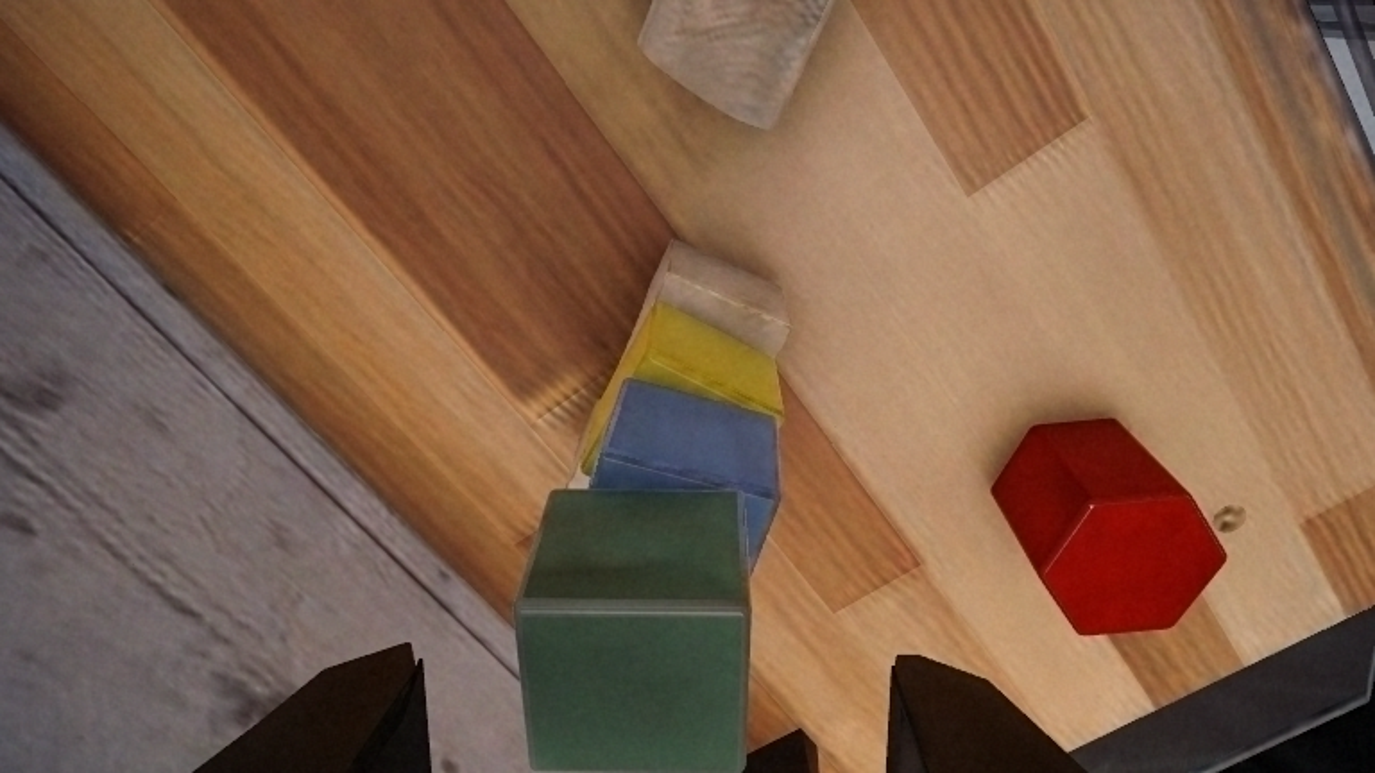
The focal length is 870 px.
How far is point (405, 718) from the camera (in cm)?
9.2
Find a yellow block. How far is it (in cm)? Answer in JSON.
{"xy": [683, 353], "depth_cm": 16.1}
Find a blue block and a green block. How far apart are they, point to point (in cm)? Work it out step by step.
Blue block: pixel (686, 450), depth ~ 13.7 cm
Green block: pixel (657, 605), depth ~ 10.7 cm
Gap in the image plane ~ 1.7 cm
Depth gap = 13.7 - 10.7 = 3.0 cm
Straight-line distance = sqrt(gap in the image plane**2 + depth gap**2) = sqrt(1.7**2 + 3.0**2) = 3.4 cm
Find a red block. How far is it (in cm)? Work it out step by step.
Location: (1089, 494)
Edge pixels: (1035, 571), (1175, 477)
Apparent span = sqrt((1175 - 1035)**2 + (571 - 477)**2) = 169 px
True span ~ 3.7 cm
Depth = focal length * true span / apparent span = 870 * 3.7 / 169 = 19.0 cm
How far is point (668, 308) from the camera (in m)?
0.18
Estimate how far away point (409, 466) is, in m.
0.23
